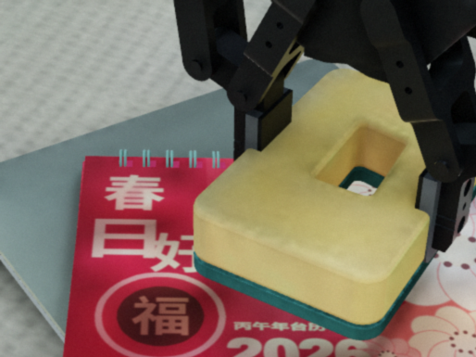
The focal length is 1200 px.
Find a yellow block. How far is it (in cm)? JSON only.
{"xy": [358, 248], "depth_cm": 38.4}
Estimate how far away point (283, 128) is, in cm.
43.3
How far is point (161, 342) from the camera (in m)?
0.455
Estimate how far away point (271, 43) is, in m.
0.385
